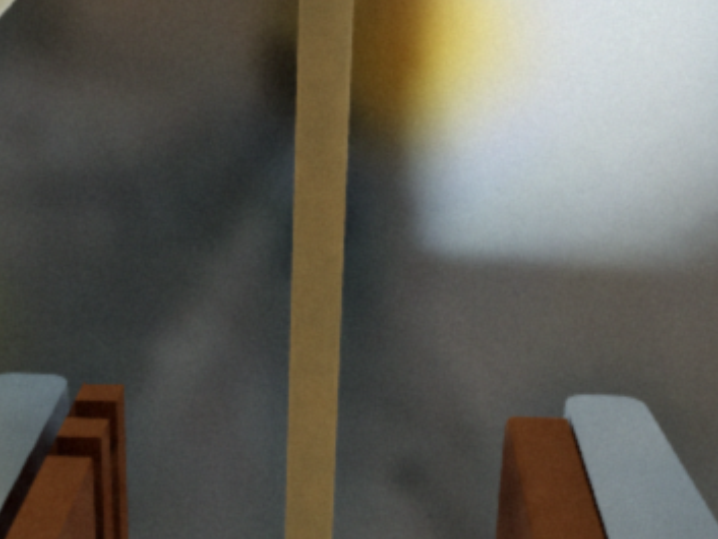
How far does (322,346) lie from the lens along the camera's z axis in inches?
3.09

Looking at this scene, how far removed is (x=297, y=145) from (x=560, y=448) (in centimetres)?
2.3

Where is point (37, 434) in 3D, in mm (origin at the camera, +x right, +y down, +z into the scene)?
(-15, 8, 63)

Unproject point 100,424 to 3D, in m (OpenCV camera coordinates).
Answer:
(-0.012, 0.007, 0.063)

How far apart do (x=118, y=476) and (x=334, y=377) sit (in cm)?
1.7

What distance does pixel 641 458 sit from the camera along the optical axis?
2.46 inches

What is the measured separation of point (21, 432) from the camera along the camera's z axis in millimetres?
63

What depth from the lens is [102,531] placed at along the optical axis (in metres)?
0.06

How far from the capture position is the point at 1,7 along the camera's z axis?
0.236 feet

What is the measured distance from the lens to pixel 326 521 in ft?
0.27

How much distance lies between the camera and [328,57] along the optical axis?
73 mm

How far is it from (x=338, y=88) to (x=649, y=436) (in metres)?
0.03

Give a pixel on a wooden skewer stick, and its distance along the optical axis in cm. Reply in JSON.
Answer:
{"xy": [308, 444], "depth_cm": 8.0}

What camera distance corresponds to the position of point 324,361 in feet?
0.26
